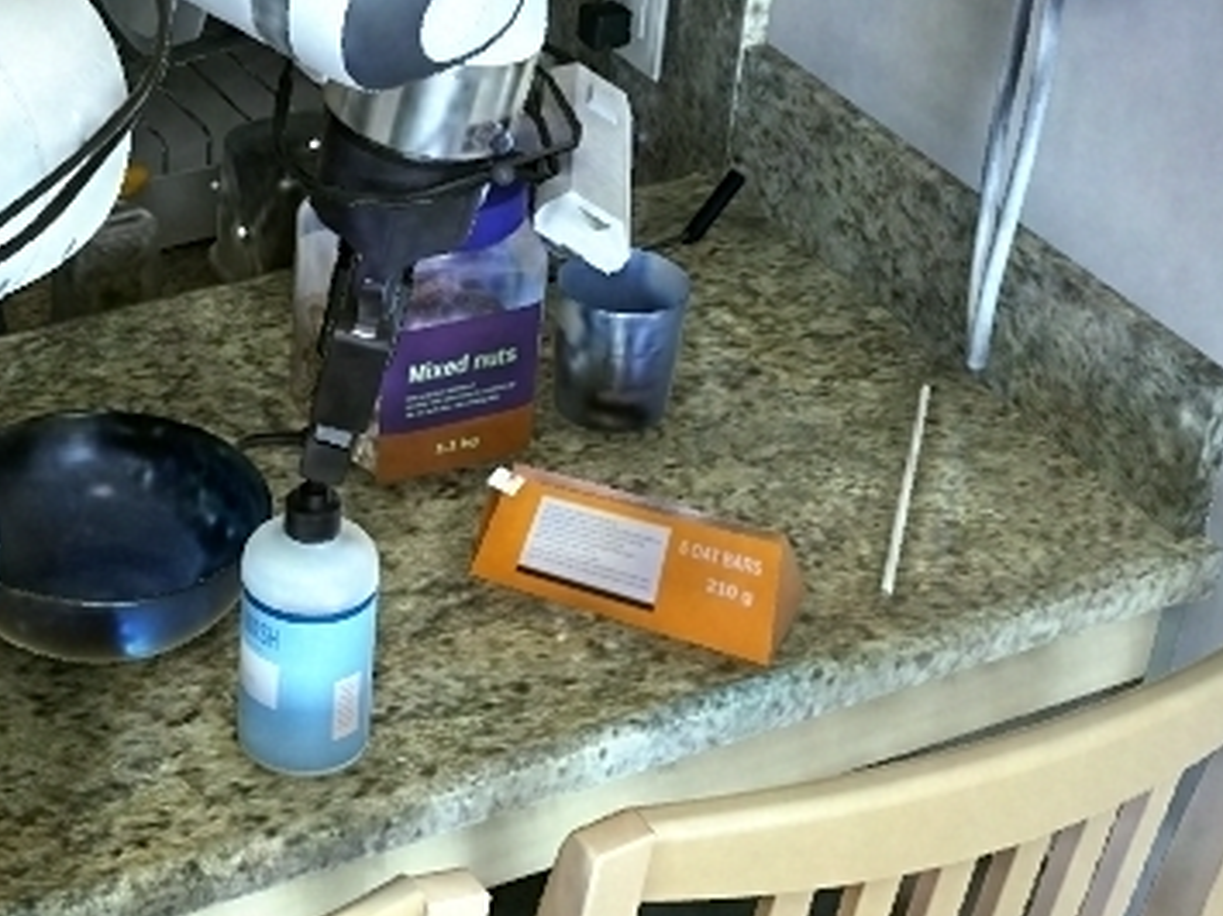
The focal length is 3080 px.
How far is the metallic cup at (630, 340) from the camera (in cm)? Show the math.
Actual size: about 7.3 cm
Edges: (555, 338), (681, 342)
Size in the image = sqrt((681 - 555)^2 + (342 - 338)^2) = 126 px
Depth = focal length * actual size / size in the image = 3080 * 7.3 / 126 = 178.4 cm
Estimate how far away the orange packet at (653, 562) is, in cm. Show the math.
Actual size: about 18.0 cm
Edges: (482, 511), (799, 606)
Size in the image = sqrt((799 - 482)^2 + (606 - 511)^2) = 331 px
Depth = focal length * actual size / size in the image = 3080 * 18.0 / 331 = 167.5 cm
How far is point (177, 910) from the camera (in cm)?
150.0
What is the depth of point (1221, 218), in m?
1.660
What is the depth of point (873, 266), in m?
1.923
